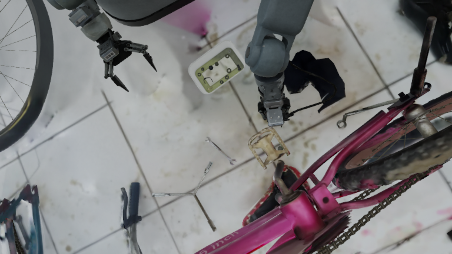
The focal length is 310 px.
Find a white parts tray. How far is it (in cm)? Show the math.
Pixel: (222, 50)
Edges: (194, 83), (239, 51)
Apparent span = √((239 - 194)² + (83 - 51)²) = 55 px
Physical span ≈ 18.7 cm
Depth = focal length · physical span / apparent span = 310 · 18.7 / 55 = 105.4 cm
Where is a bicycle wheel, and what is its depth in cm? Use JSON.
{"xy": [43, 36], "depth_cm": 115.7}
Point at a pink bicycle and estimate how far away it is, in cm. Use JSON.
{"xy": [300, 233], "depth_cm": 54.3}
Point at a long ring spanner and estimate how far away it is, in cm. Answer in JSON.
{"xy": [366, 109], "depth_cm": 98.6}
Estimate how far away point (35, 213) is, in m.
1.106
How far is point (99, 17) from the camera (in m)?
0.770
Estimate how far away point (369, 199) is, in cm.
57.1
